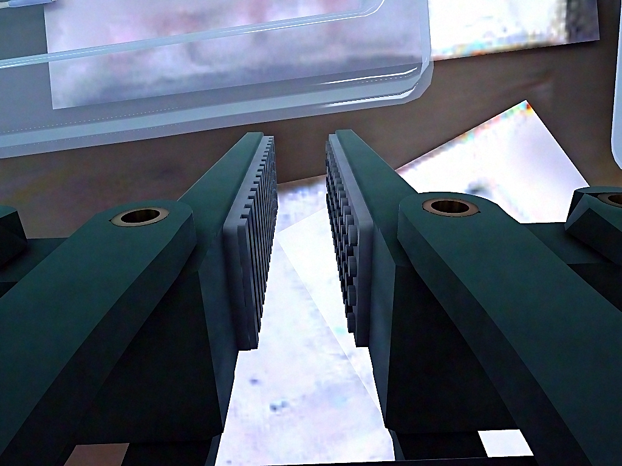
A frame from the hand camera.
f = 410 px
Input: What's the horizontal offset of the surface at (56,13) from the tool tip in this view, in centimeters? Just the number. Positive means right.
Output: -8.2
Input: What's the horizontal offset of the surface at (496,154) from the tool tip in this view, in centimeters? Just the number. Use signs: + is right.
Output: 7.0
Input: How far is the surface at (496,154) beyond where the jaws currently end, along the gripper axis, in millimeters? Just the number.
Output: 28
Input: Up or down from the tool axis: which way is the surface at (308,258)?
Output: down
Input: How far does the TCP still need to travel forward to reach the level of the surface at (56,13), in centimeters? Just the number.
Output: 4.3
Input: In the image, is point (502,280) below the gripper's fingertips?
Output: yes
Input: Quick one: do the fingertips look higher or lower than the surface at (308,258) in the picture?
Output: higher
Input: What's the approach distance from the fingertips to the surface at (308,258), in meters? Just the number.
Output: 0.020
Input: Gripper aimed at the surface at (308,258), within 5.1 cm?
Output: yes
